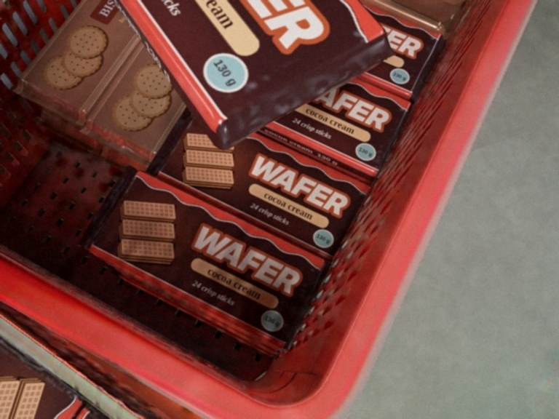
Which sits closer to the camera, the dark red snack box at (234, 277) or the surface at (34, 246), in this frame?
The nearer one is the dark red snack box at (234, 277).
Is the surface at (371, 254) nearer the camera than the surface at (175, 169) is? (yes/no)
Yes.
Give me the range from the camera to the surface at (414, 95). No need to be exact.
About 53cm from the camera.
